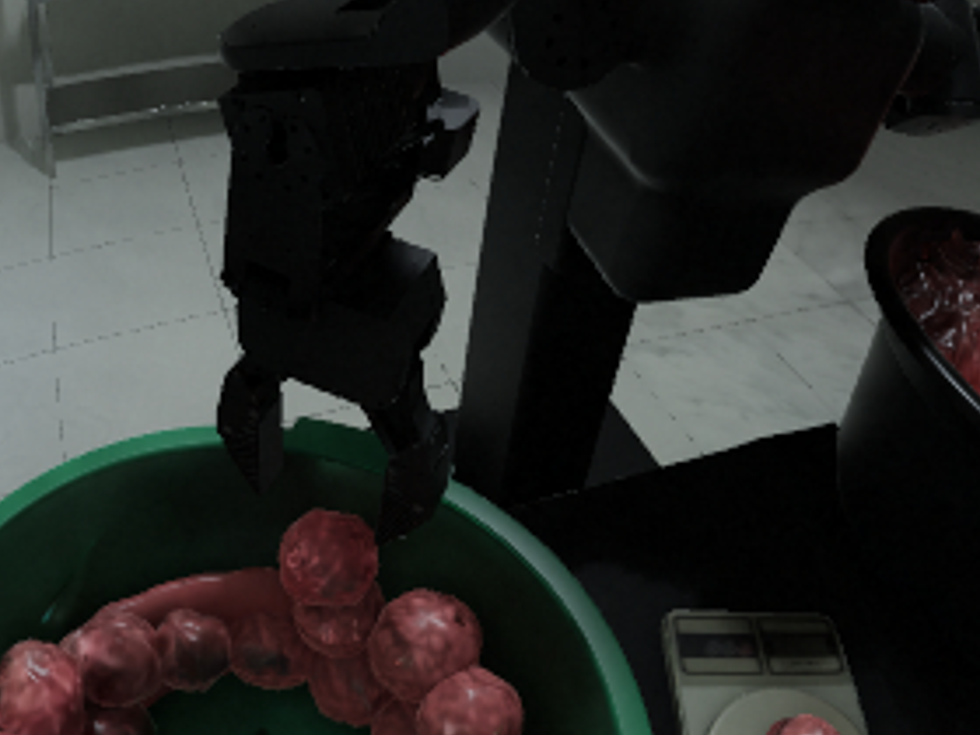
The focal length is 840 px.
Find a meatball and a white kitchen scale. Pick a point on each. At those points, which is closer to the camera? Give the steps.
Meatball: pixel (337, 551), depth ≈ 48.6 cm
White kitchen scale: pixel (715, 659), depth ≈ 63.3 cm
Compare the depths: 48.6 < 63.3
Closer: meatball
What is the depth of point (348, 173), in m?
0.259
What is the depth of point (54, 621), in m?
0.464
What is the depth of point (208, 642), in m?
0.501
